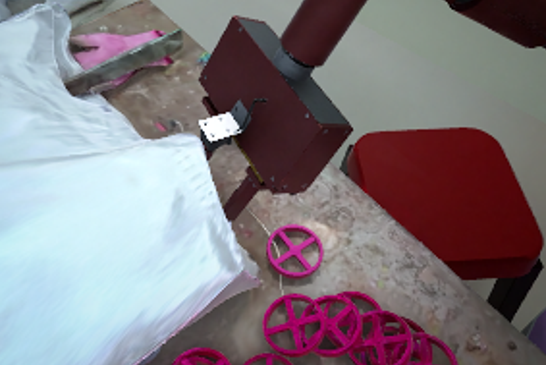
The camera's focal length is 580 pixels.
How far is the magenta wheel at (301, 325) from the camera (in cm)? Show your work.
True span ≈ 6.7 cm
Endpoints: (262, 325), (326, 325)
Span in pixels = 326 − 262 = 64 px
Depth = focal length × true span / span in pixels = 580 × 6.7 / 64 = 60.7 cm
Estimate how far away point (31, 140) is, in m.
0.592
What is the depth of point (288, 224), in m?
0.670
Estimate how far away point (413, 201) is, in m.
1.004
